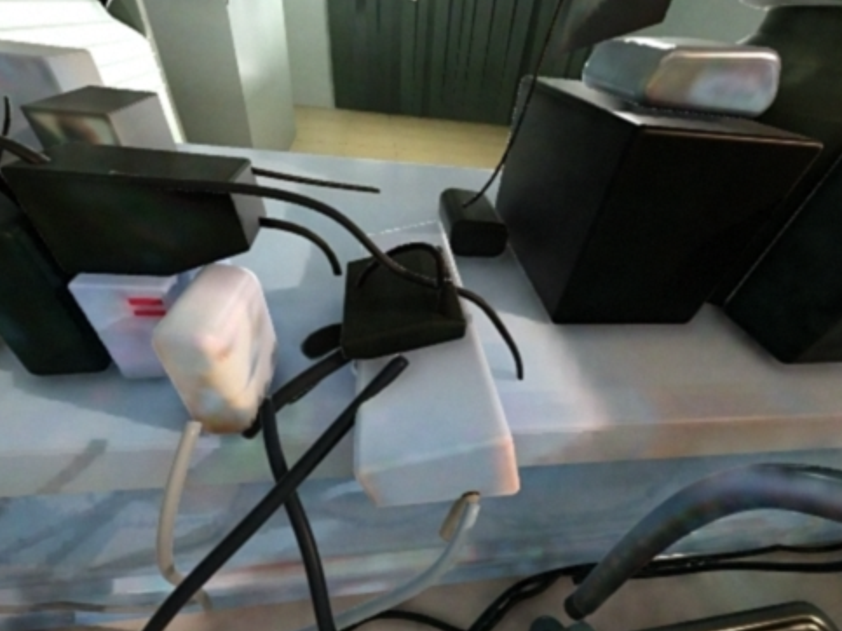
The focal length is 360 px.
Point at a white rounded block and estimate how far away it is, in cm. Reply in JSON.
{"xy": [234, 328], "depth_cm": 15.2}
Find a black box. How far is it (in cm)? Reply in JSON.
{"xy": [633, 215], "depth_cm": 22.3}
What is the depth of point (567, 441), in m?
0.22
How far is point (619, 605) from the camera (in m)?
0.36
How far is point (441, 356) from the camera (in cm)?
17.5
